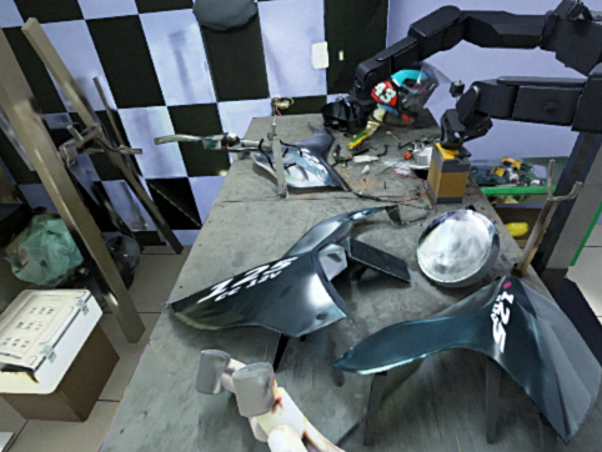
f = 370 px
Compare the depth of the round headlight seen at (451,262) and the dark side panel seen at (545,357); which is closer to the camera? The dark side panel.
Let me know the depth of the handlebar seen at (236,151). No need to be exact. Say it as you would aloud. One hundred thirty-six centimetres.
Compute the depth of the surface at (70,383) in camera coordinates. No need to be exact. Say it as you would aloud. One hundred fifty-two centimetres.
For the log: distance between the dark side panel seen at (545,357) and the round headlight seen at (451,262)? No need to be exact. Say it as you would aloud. Twenty-five centimetres.
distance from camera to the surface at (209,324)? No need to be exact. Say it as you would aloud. Sixty-seven centimetres.
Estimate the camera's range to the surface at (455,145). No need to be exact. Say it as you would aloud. Ninety-seven centimetres.
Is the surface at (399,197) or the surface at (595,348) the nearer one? The surface at (399,197).
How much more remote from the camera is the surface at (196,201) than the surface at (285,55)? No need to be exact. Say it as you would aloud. Fifty-four centimetres.
